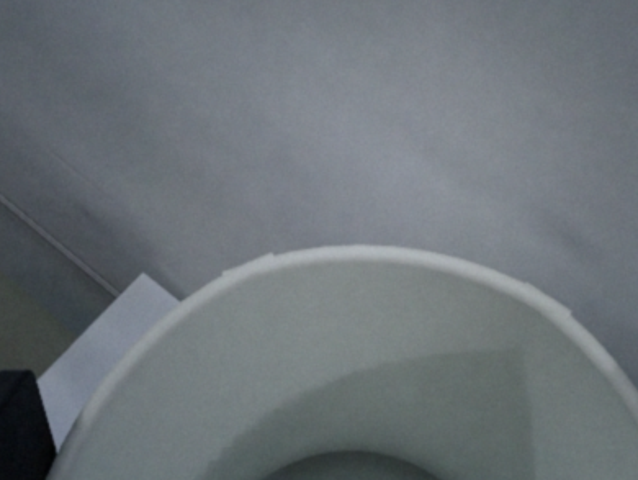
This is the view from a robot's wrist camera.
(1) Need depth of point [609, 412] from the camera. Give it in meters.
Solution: 0.109
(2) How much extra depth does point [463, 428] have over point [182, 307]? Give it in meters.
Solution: 0.046
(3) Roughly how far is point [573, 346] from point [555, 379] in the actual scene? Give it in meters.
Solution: 0.010
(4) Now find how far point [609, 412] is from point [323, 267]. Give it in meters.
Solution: 0.033
